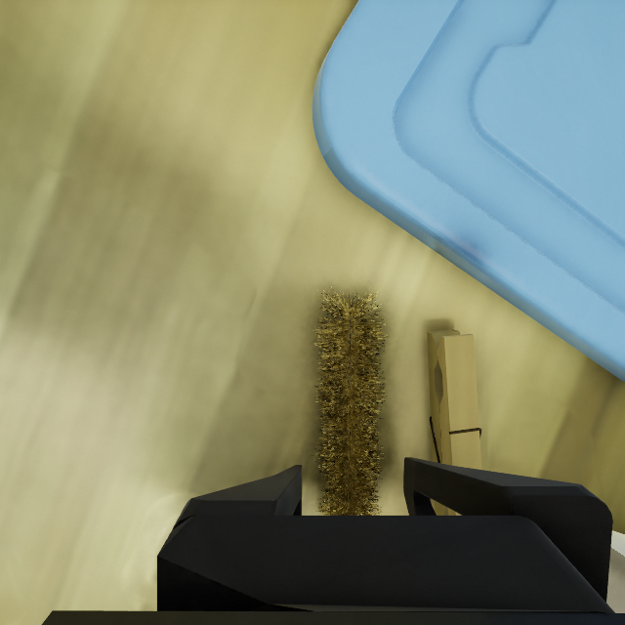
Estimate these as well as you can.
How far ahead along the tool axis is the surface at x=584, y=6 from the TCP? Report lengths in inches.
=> 0.4 in.
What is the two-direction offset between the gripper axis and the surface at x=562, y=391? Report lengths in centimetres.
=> Right 9.4 cm, up 2.7 cm.
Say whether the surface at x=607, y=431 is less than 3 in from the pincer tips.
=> No.
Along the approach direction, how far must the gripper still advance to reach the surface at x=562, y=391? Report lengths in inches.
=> 0.9 in.
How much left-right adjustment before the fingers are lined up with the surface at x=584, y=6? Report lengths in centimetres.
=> Right 8.5 cm.
